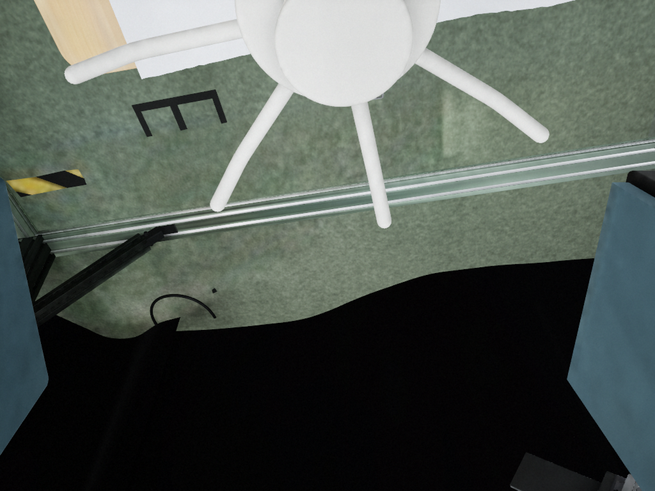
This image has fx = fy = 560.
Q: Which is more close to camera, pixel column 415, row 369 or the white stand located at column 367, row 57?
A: The white stand located at column 367, row 57.
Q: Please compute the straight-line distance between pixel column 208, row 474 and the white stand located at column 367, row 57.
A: 1.44 metres.
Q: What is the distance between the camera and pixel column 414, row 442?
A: 1.28 metres.
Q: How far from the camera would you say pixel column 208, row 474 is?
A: 1.38 metres.
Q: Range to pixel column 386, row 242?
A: 1.58 metres.
